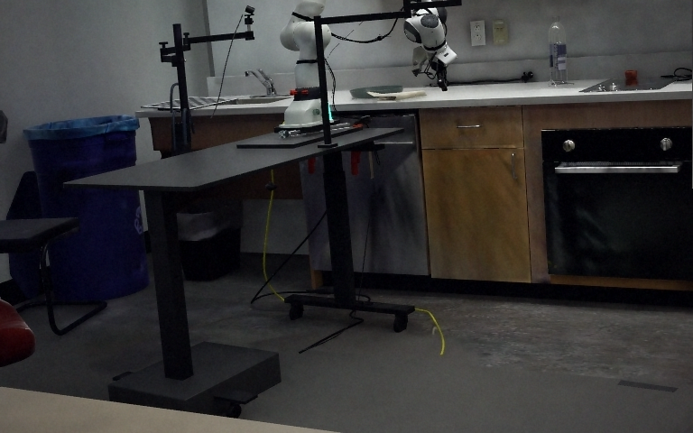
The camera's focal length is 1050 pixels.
What depth does the camera see the cupboard door at pixel (468,234) at?
A) 4.45 m
B) 7.90 m
A) 4.45 m

How far is the black chair at pixel (22,230) located from the wooden drawer at pixel (482,133)?
A) 2.00 m
B) 1.27 m
A) 2.00 m

Work out how far the black chair at pixel (22,230) is from the camera's viewpoint.
A) 2.23 m
B) 4.51 m
B) 4.51 m

What distance separates the wooden drawer at pixel (482,133) from the camera?
A) 4.32 m
B) 8.15 m
A) 4.32 m

